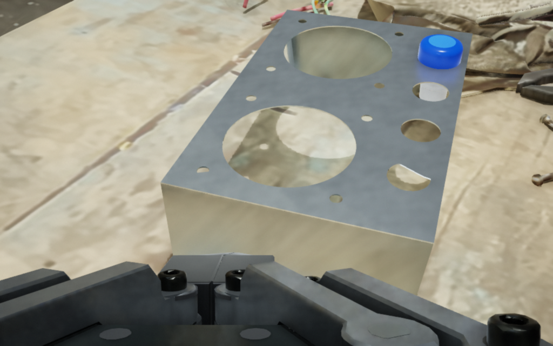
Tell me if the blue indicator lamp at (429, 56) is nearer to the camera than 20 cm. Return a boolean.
False
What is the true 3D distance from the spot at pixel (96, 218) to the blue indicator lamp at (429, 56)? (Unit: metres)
Around 0.230 m.
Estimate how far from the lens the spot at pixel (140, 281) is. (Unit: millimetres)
96 mm.
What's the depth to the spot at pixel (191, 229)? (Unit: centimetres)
That's 30.5 cm.
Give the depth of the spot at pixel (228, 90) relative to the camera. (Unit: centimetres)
I'd estimate 35.7 cm.
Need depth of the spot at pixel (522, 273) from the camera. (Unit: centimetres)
Depth: 32.4 cm.
